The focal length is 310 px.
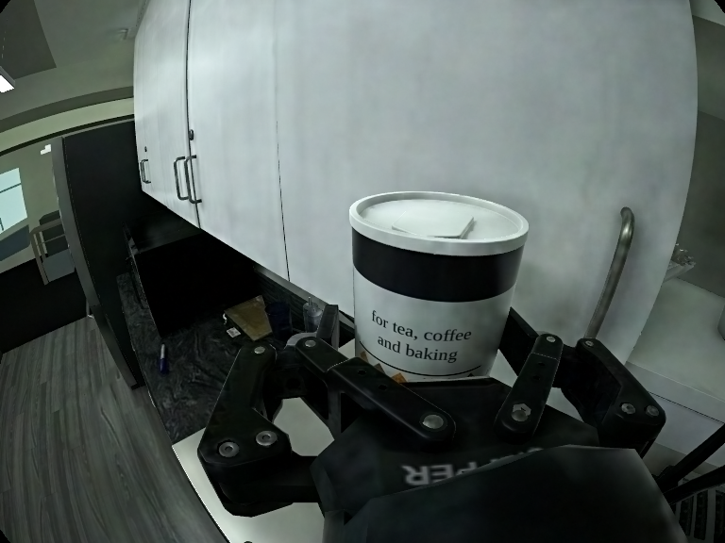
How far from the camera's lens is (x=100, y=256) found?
4.429 ft

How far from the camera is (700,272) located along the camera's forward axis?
0.849 feet

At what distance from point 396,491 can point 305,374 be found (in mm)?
62

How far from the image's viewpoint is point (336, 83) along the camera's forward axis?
252 millimetres

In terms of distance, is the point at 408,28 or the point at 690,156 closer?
the point at 690,156

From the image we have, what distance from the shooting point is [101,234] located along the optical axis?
132.3 cm

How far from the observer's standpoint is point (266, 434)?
0.217 feet

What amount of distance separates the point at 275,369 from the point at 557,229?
0.182 metres

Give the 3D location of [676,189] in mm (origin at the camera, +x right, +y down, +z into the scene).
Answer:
(179, -47, 104)

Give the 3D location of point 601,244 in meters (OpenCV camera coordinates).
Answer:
(0.149, -0.017, 0.150)

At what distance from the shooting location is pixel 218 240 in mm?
1055

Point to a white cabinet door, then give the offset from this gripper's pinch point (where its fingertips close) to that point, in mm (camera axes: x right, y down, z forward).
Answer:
[250,183], offset (-198, -155, 255)

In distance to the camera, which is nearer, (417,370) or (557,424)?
(557,424)

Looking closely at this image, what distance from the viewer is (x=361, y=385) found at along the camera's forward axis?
0.082m

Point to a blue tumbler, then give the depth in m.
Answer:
(281, 311), 1.041 m

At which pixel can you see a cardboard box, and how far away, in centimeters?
[243,313], 114.1 centimeters

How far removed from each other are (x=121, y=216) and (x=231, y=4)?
1.614 metres

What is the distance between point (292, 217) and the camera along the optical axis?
1.223ft

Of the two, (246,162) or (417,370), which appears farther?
(246,162)

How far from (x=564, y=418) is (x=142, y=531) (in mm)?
1865
